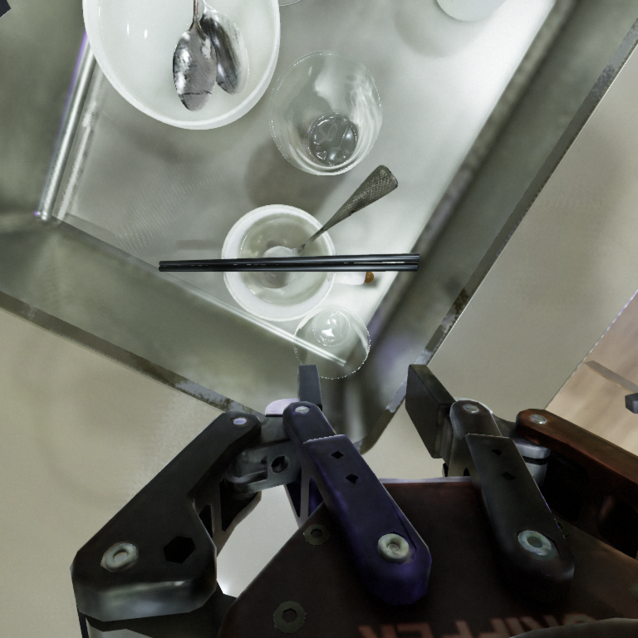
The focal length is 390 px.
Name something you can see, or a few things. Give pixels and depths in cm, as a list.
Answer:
- small glass (331, 351): 44.2 cm
- chopstick (377, 259): 35.8 cm
- black utensil (291, 268): 36.1 cm

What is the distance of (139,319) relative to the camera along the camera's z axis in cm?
36.4

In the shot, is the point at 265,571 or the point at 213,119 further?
the point at 213,119

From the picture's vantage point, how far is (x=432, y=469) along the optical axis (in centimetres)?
30.2

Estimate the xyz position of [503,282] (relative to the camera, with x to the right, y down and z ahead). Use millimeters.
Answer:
(122, -24, 259)

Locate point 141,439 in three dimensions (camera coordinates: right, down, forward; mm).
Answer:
(-138, 93, 303)

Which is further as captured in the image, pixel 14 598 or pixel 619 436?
pixel 619 436

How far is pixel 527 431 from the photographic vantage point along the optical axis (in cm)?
11.7

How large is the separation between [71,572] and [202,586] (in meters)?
0.022

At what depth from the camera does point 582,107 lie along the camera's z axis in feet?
0.790

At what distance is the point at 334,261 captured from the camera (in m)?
0.359

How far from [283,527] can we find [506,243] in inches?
10.88

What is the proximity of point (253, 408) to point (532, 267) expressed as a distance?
0.235 meters

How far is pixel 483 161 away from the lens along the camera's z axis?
1.256ft

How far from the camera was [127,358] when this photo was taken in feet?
0.966

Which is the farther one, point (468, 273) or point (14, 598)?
point (14, 598)

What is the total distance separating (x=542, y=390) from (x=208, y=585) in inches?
10.94

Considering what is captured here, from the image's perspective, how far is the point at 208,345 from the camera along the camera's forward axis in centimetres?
38.1
